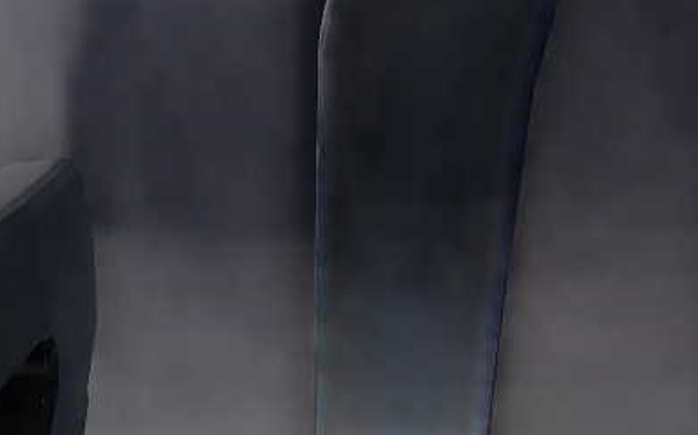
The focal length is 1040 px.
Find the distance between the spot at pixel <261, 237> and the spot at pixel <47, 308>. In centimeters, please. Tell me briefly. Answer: Roughly 2.7 centimetres.
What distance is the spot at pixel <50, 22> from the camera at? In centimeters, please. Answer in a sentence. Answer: The camera is 7.7 centimetres from the spot at pixel <50, 22>.
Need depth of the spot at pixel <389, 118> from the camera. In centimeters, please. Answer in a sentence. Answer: The camera is 7.9 centimetres from the spot at pixel <389, 118>.
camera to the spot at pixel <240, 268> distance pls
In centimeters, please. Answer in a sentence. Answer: I'd say 9.2 centimetres.
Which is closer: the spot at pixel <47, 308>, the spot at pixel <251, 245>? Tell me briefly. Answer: The spot at pixel <47, 308>, I think.
